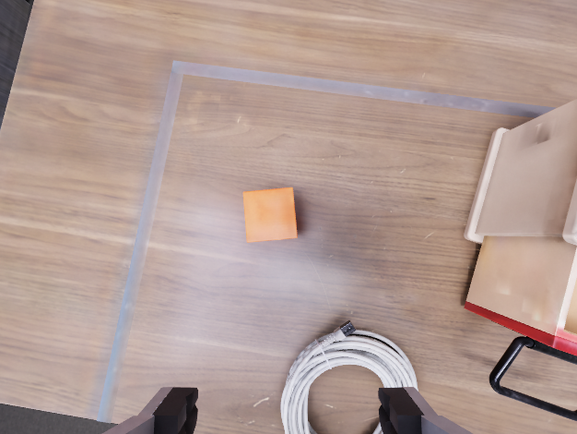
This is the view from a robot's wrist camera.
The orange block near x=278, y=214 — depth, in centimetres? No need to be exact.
About 23 centimetres from the camera.
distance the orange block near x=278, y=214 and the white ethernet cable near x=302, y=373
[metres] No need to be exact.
roughly 0.18 metres
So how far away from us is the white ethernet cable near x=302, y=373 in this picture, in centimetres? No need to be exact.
Approximately 25 centimetres.
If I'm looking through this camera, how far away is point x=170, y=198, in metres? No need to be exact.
The depth is 0.28 metres.
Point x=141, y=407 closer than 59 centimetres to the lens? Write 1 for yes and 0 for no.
1
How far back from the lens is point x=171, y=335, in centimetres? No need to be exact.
27 centimetres or so.
